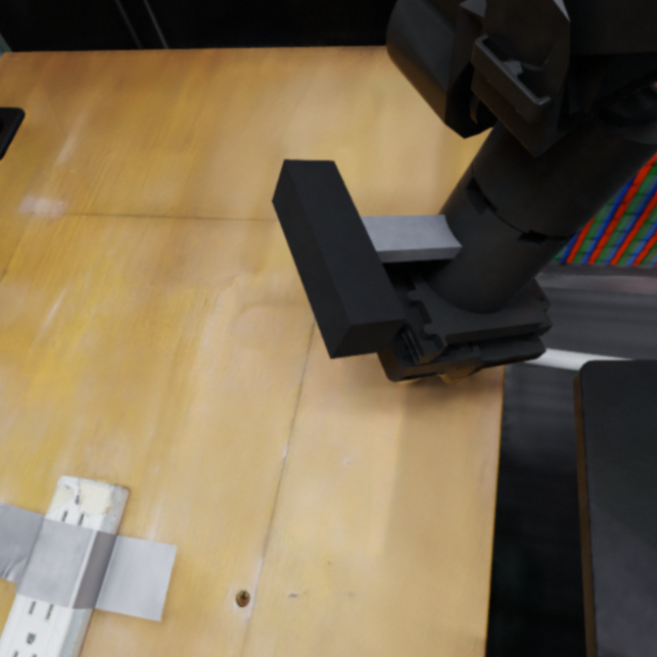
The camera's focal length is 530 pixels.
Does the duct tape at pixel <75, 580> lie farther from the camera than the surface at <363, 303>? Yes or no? yes
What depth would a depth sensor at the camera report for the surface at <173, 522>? 36.5 centimetres
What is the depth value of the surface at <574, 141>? 19.5 centimetres
